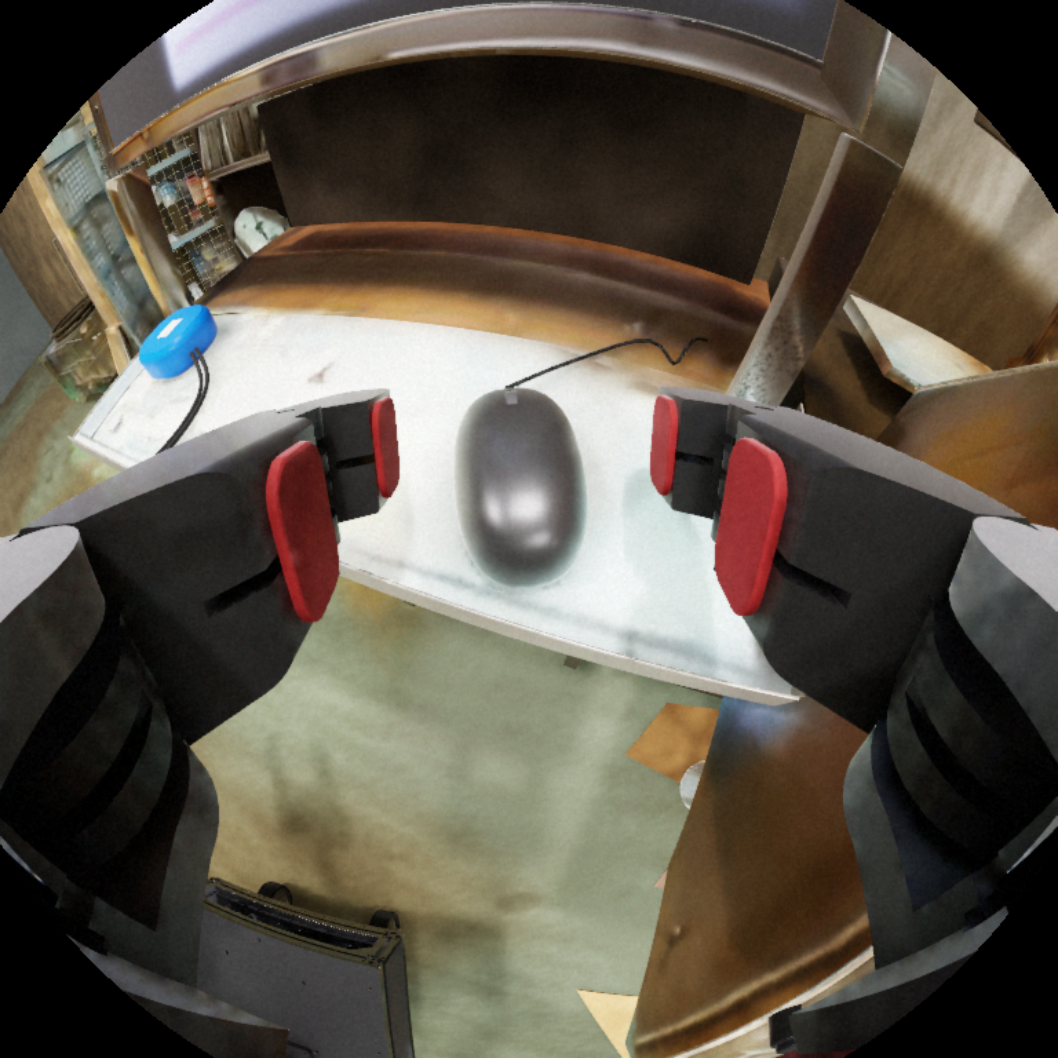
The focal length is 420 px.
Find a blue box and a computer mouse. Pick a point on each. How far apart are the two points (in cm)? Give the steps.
Blue box: at (179, 338), depth ≈ 23.8 cm
Computer mouse: at (524, 469), depth ≈ 16.4 cm
Difference in the image plane ≈ 31.3 cm
Depth difference = 23.8 − 16.4 = 7.4 cm
Distance = √(difference in the image plane² + depth difference²) = √(31.3² + 7.4²) = 32.2 cm
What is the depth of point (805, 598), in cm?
6.0
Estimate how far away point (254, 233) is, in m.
1.06
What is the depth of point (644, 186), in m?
0.27
